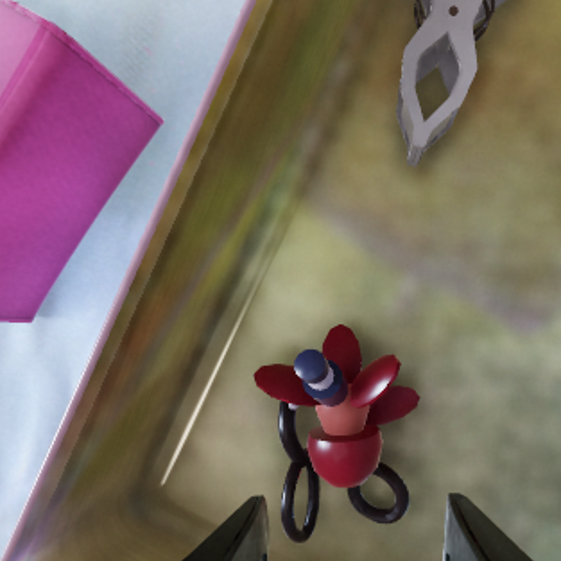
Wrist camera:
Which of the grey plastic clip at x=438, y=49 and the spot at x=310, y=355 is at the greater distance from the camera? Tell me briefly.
The grey plastic clip at x=438, y=49, I'd say.
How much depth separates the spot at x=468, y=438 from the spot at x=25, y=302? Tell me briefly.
About 32 mm further away.
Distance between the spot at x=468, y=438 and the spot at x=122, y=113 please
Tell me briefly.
The distance is about 171 mm.
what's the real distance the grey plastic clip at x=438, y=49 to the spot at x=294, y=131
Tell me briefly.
About 60 mm, straight-line.
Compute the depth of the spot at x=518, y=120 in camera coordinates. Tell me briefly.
I'd estimate 151 mm.
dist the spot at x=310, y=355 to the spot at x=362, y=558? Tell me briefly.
My estimate is 103 mm.
